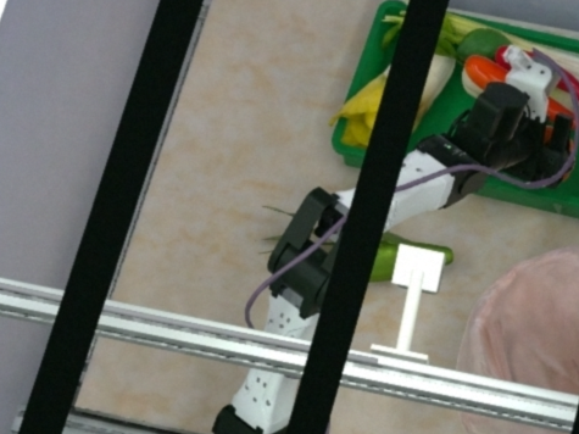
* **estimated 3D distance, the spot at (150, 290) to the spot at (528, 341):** 0.54 m
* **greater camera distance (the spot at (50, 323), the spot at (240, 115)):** the spot at (240, 115)
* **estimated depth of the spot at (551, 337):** 4.30 m
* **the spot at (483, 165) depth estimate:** 4.28 m
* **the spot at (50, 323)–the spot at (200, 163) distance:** 1.17 m
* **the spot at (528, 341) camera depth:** 4.30 m
